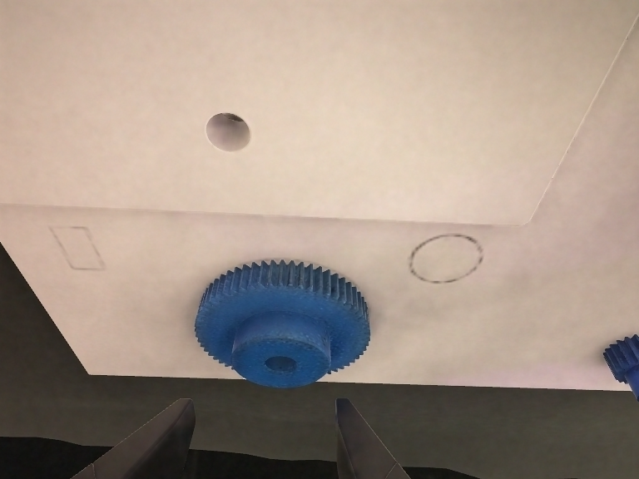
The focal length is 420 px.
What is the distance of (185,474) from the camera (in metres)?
0.68

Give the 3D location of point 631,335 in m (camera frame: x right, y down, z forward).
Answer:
(0.123, 0.038, 0.166)

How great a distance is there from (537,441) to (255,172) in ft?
0.87

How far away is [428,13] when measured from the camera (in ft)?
0.24

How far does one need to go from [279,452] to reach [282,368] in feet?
0.48

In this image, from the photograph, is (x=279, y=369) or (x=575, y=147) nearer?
(x=575, y=147)

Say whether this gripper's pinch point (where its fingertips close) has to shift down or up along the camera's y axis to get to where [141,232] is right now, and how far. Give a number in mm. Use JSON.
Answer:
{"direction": "up", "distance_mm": 56}

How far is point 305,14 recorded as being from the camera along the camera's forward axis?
2.89 inches

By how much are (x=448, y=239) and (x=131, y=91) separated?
0.310 feet

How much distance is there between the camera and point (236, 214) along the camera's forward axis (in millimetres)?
124

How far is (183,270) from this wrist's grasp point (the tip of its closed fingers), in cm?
5.2

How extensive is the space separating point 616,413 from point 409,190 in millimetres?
221

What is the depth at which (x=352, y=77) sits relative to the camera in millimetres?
81

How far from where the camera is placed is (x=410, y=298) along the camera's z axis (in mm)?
150

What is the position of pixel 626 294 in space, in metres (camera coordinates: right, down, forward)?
(0.108, 0.019, 0.148)

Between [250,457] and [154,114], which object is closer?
[154,114]

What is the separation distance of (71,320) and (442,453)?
0.23 m

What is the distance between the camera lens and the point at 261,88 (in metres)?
0.08

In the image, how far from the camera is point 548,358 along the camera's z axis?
7.03 inches

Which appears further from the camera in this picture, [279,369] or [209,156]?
[279,369]

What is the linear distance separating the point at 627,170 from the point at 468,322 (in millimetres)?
74

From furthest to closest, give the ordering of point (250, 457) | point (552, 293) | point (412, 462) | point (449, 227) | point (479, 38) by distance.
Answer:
point (250, 457)
point (412, 462)
point (552, 293)
point (449, 227)
point (479, 38)

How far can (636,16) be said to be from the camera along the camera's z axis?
0.07 meters

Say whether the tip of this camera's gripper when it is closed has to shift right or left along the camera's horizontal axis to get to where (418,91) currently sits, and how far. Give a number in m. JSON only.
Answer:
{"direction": "right", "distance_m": 0.037}

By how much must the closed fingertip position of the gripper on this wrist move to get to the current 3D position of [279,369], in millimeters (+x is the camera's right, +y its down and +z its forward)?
(3, -8, 13)

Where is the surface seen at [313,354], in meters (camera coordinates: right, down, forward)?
(-0.002, 0.038, 0.139)

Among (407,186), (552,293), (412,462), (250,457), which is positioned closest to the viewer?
(407,186)
